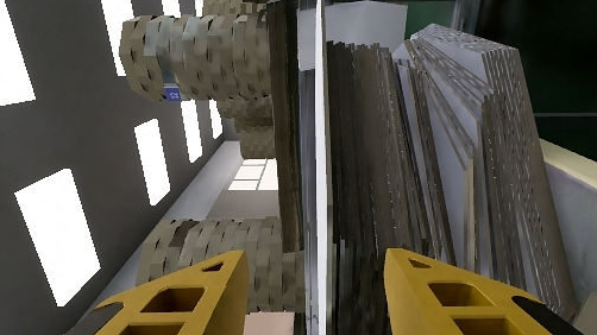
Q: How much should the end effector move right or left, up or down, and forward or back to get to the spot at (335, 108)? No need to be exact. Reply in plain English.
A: Estimate: 1 centimetre to the right, 1 centimetre up and 11 centimetres forward.
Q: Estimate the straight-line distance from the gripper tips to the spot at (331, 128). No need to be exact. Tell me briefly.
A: Estimated at 10 centimetres.
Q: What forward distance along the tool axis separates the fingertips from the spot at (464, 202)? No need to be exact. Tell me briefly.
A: 6 centimetres or so.
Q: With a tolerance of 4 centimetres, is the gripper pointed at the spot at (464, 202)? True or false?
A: False
